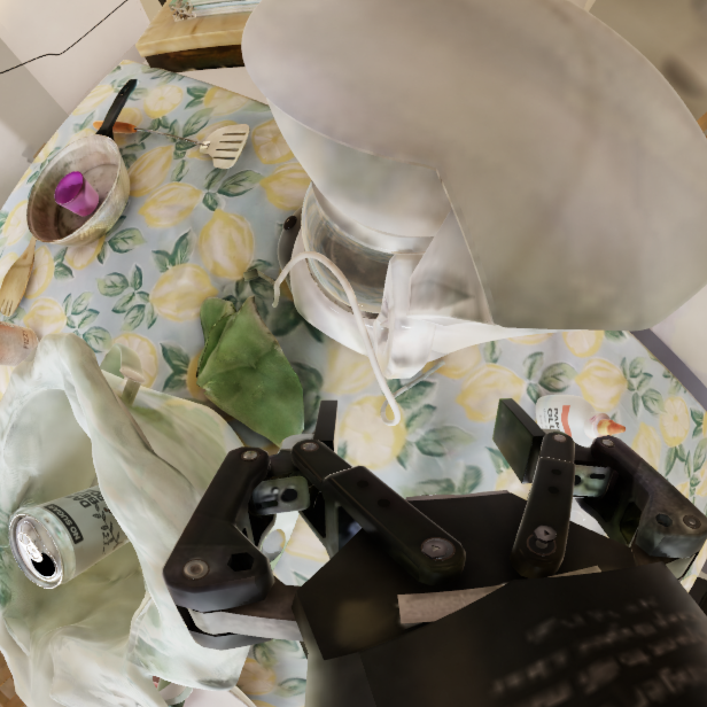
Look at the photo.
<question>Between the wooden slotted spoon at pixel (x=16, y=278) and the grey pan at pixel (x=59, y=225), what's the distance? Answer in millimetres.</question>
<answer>Approx. 102 millimetres</answer>
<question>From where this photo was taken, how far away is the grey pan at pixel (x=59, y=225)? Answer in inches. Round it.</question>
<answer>Approx. 16 inches</answer>
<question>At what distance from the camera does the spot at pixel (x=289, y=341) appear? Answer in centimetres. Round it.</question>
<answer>Approx. 40 centimetres</answer>
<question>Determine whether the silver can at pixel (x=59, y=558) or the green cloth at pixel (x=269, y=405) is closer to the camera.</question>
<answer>The silver can</answer>
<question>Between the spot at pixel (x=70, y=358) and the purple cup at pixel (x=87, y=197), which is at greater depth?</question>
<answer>The purple cup at pixel (x=87, y=197)</answer>
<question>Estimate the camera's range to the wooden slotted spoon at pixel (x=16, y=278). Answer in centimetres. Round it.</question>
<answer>Approx. 38 centimetres</answer>
